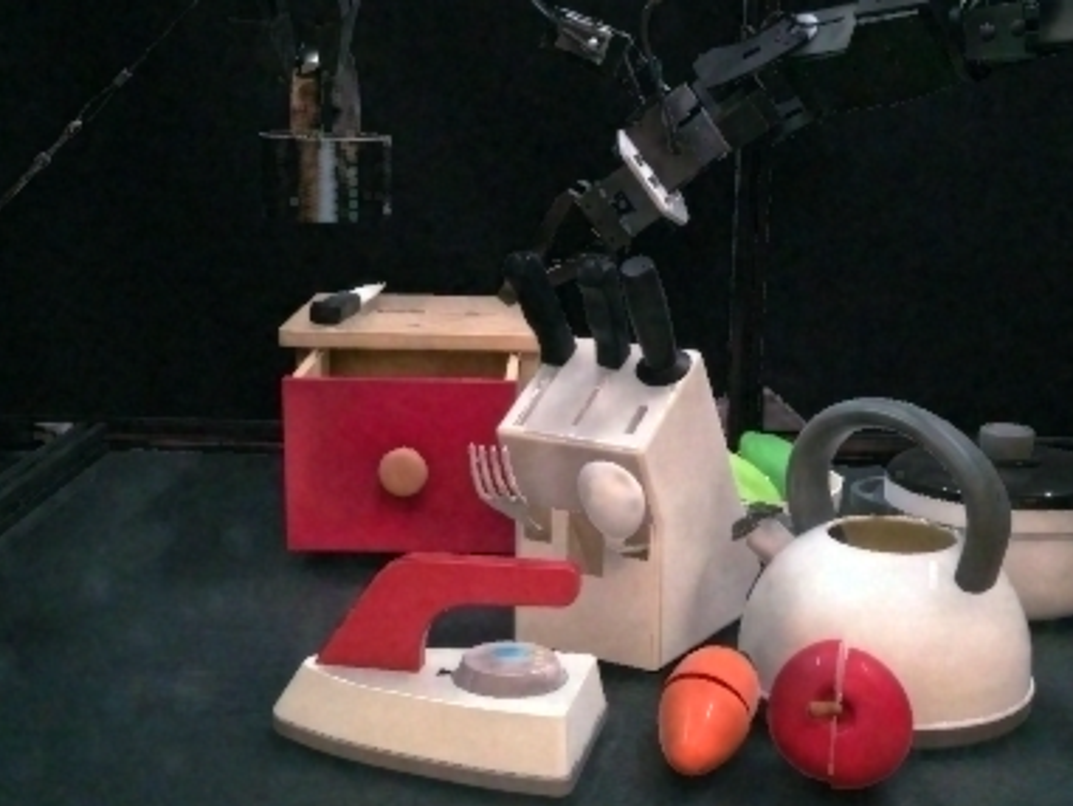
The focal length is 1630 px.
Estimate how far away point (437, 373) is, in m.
0.92
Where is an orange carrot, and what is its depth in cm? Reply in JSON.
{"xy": [702, 689], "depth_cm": 59.6}
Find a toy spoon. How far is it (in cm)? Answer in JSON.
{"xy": [604, 494], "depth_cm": 64.7}
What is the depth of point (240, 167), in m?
1.05
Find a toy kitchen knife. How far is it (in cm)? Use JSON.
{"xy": [592, 283], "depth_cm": 64.5}
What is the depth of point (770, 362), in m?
1.08
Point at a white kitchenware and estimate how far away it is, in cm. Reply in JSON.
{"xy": [835, 573], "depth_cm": 63.7}
